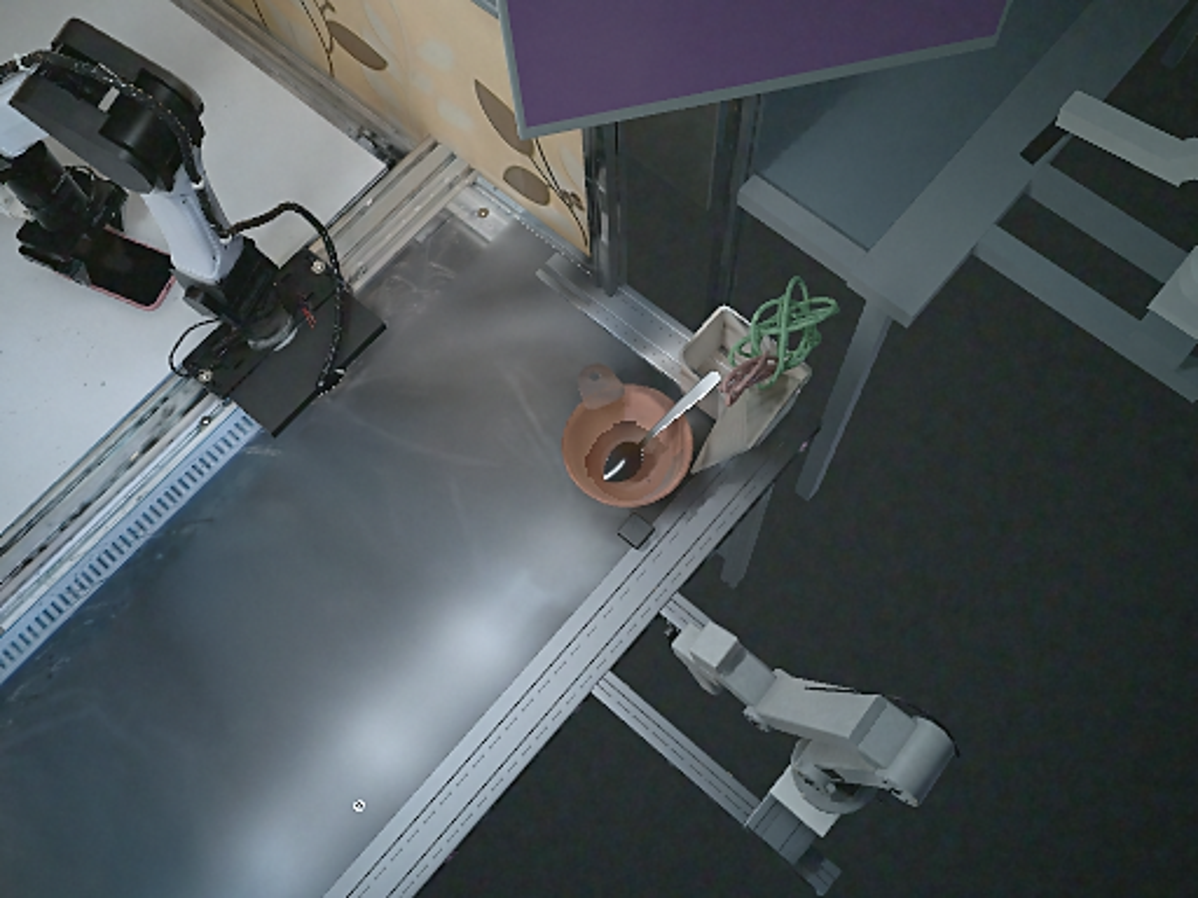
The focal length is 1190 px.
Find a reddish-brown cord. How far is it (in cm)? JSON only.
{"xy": [733, 377], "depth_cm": 112.7}
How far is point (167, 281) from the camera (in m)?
1.399
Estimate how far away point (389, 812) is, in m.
1.186
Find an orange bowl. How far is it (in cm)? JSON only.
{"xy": [586, 452], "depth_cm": 129.6}
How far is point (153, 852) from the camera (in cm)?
118.0
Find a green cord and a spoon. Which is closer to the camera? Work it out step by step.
Green cord: pixel (782, 344), depth ~ 116.4 cm
Spoon: pixel (628, 461), depth ~ 128.9 cm
Depths: 116.4 < 128.9
Closer: green cord
